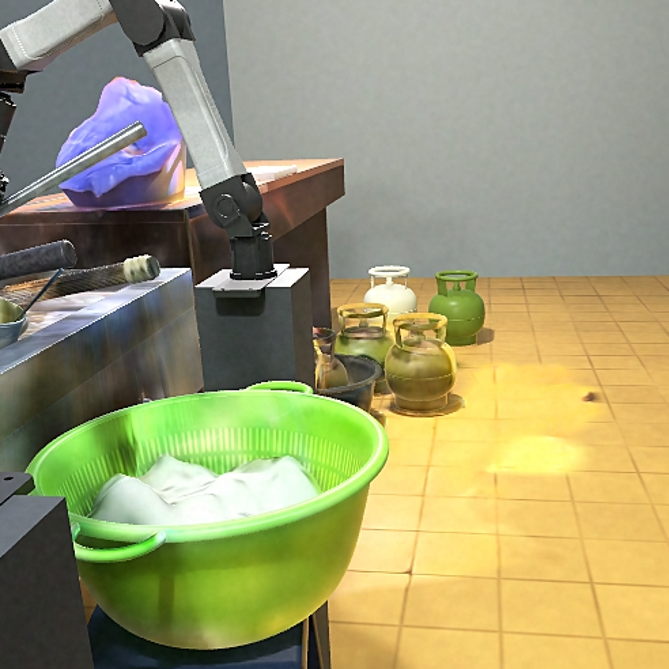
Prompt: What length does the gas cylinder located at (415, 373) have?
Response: 0.37 m

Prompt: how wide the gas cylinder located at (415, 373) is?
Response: 0.25 m

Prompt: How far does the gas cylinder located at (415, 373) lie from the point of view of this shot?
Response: 2.80 m

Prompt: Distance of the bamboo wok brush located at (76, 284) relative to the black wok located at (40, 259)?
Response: 0.25 m

